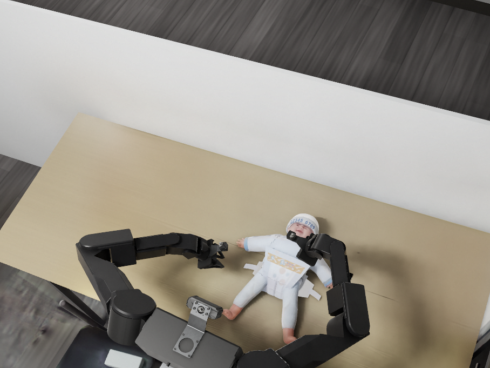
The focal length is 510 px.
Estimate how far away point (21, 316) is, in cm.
276.3
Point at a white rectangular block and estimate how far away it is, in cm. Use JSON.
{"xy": [121, 358], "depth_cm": 218.5}
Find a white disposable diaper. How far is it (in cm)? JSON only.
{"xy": [285, 275], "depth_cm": 190.3}
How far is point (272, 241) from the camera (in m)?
1.975
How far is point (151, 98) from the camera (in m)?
2.107
